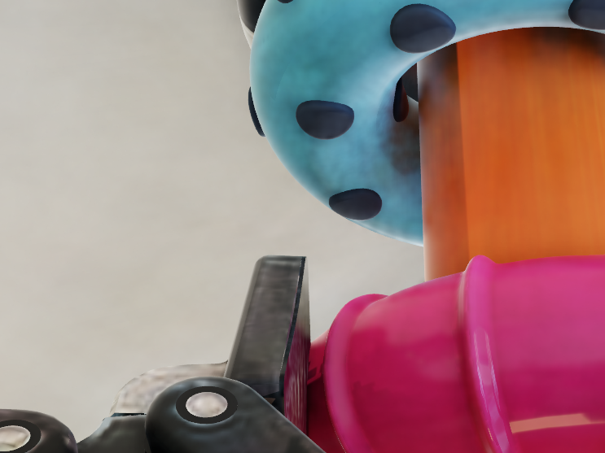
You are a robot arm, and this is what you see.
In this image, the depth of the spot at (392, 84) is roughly 8.0 inches.
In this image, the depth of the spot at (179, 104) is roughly 11.4 inches.
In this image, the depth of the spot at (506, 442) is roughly 5.7 inches.
